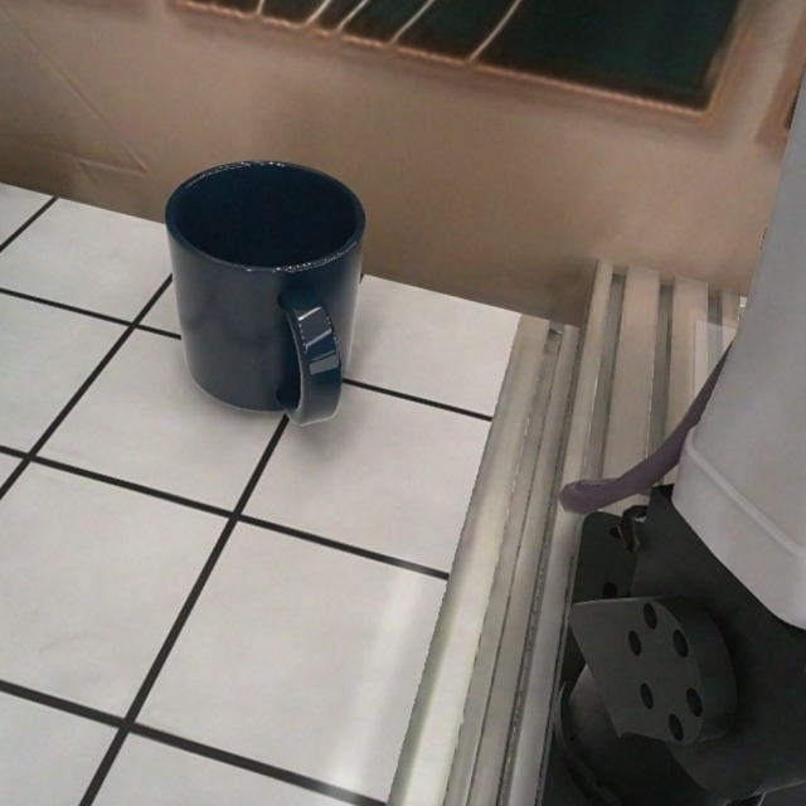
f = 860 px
Set the gripper width for the dark blue mug at (244, 324): how wide is it?
Approx. 8 centimetres
Estimate how far from the lens the dark blue mug at (244, 324) is.
Approx. 38 centimetres
What's your best estimate of how long the dark blue mug at (244, 324) is?
Approx. 12 centimetres
